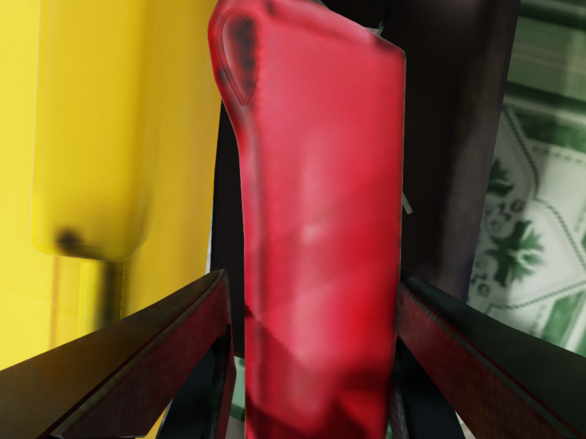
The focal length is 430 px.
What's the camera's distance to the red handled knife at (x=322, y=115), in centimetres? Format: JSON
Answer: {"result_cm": 8.1}
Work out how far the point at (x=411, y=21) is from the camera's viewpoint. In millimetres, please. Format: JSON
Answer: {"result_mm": 338}
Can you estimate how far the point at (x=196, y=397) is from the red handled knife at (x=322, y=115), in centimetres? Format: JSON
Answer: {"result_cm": 5.7}
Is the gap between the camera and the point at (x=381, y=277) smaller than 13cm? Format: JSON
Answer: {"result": true}
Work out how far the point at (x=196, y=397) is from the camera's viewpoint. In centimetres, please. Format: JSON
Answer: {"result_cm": 7.9}
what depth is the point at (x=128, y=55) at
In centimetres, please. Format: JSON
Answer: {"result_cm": 10.3}
